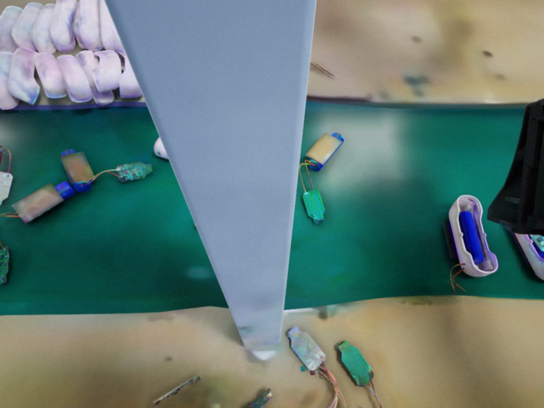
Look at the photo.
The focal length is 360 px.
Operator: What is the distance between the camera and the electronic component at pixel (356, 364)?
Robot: Roughly 33.5 cm from the viewpoint.
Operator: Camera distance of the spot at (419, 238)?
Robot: 41.9 cm from the camera.
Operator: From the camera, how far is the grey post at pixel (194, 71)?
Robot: I'd estimate 6.9 cm.
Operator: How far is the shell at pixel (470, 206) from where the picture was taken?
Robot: 41.5 cm from the camera.
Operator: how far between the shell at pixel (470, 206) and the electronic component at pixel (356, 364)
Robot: Roughly 22.6 cm in a straight line.
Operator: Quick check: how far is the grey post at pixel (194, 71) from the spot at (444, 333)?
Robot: Roughly 37.6 cm.
